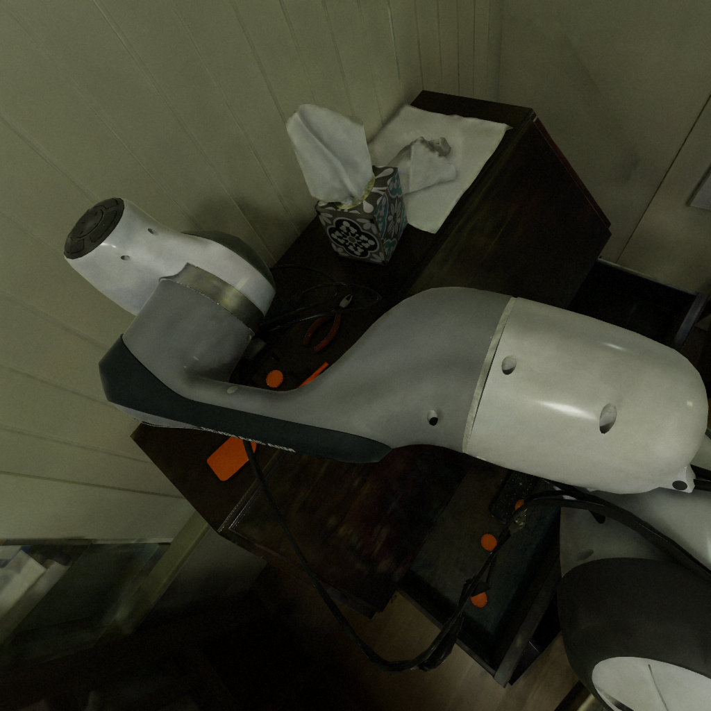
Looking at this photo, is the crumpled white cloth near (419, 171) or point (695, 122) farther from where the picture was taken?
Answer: point (695, 122)
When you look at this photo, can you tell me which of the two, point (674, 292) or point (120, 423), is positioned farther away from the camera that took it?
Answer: point (674, 292)
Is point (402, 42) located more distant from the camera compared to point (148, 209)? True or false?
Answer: true
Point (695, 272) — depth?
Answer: approximately 1.328 m
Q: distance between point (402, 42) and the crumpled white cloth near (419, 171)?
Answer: approximately 0.313 m
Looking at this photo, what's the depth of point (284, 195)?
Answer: approximately 0.752 m
